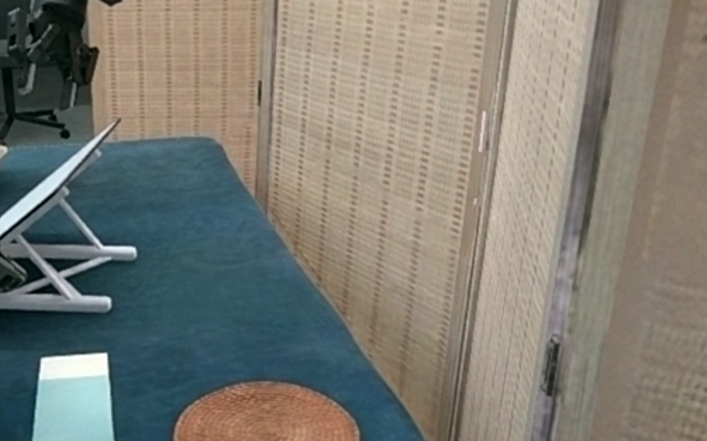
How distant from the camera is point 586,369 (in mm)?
593

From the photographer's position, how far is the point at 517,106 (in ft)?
2.915

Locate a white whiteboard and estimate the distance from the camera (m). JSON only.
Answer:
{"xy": [58, 186], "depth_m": 0.762}

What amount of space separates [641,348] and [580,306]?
1.81 inches

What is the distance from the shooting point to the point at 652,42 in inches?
20.14

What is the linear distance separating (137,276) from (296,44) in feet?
1.661

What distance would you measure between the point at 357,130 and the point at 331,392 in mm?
544

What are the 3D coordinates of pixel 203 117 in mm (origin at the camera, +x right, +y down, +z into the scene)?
(-344, -236, 1841)

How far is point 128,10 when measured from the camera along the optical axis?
173.1 centimetres

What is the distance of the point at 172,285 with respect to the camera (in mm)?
946

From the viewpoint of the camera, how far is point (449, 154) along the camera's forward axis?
1.102 m

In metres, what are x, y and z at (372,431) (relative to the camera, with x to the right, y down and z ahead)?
(0.013, 0.179, 0.710)

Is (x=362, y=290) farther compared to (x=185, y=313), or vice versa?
(x=362, y=290)

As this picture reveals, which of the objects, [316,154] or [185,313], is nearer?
[185,313]

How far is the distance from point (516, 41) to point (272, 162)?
1.810 ft

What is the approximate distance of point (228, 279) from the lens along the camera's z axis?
0.968m

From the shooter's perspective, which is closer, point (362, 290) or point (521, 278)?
point (521, 278)

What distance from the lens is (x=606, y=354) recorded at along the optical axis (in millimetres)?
589
